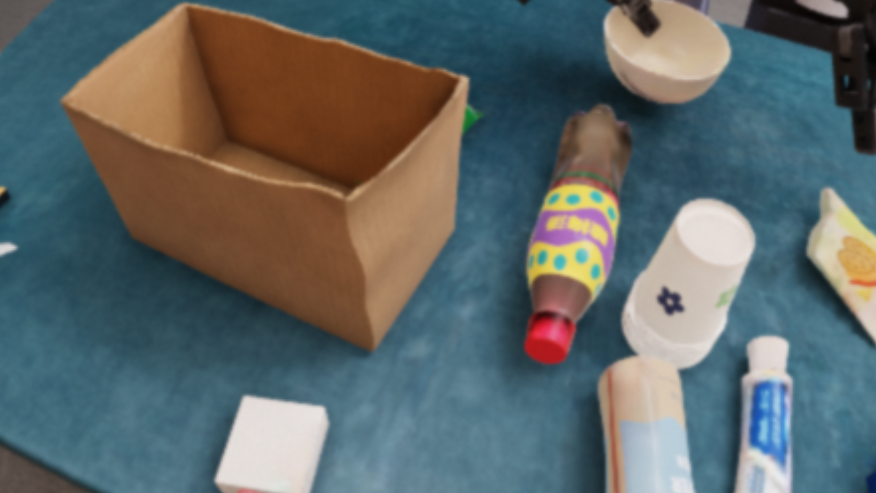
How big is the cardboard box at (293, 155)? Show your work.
Real size ≈ 29.6 cm
Edges: (99, 65), (453, 230)
Apparent size = √((453 − 99)² + (230 − 65)²) = 391 px
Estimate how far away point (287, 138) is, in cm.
60.9
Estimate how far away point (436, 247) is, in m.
0.548
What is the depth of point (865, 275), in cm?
48.0
